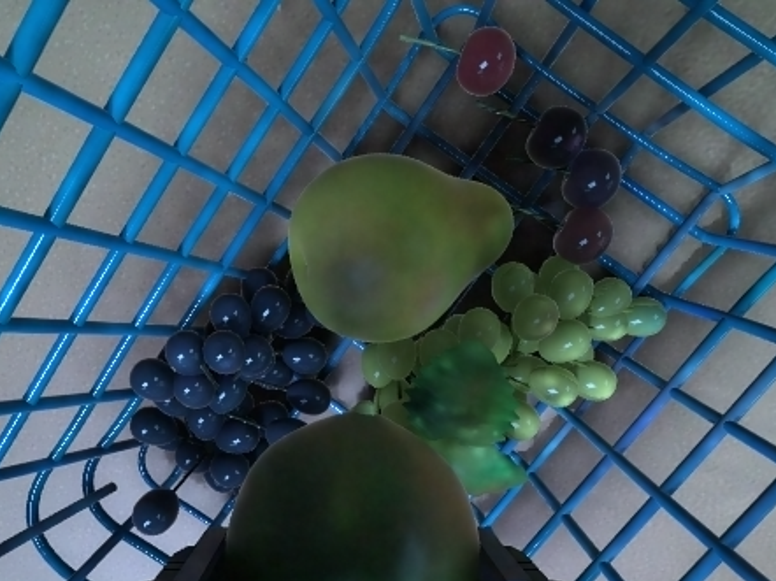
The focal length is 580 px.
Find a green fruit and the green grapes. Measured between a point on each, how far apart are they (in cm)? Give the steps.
Green fruit: pixel (399, 230), depth ≈ 18.5 cm
Green grapes: pixel (483, 390), depth ≈ 20.2 cm
Gap across the image ≈ 6.1 cm
Depth gap = 20.2 - 18.5 = 1.7 cm
Distance = √(gap across the image² + depth gap²) = √(6.1² + 1.7²) = 6.3 cm
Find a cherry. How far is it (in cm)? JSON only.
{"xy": [587, 244], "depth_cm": 22.0}
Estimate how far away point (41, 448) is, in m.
0.291
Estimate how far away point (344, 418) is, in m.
0.134
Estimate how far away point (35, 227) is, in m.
0.140
